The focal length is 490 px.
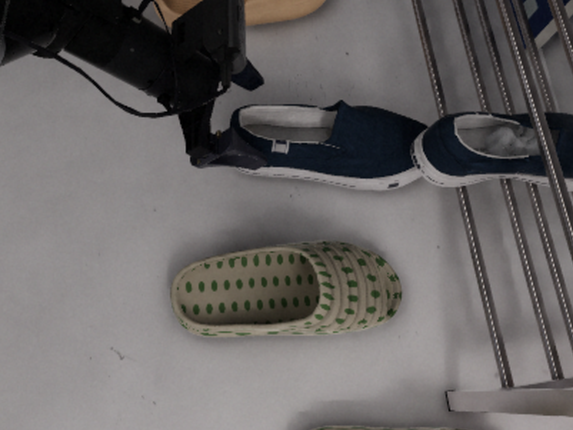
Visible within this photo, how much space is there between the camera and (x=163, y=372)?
1.663ft

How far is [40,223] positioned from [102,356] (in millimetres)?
158

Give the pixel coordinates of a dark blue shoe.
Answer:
(449, 137)

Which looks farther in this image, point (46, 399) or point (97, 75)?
point (97, 75)

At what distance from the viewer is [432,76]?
23.89 inches

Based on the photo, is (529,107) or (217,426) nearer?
(529,107)

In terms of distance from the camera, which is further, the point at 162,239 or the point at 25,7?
the point at 162,239

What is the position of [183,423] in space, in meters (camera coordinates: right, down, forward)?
(-0.102, 0.209, 0.492)

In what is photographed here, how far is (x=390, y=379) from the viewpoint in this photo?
21.21 inches

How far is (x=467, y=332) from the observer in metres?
0.57

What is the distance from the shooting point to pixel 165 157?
592 millimetres

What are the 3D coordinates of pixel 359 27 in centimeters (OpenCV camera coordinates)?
(10.5, -26.5, 70.9)

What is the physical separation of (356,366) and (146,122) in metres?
0.38

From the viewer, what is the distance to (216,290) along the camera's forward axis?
20.68 inches

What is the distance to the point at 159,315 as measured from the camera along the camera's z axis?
0.53 m

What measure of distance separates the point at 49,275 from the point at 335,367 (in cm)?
31.7

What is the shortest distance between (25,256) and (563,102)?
73.5cm

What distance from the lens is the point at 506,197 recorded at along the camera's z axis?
563 millimetres
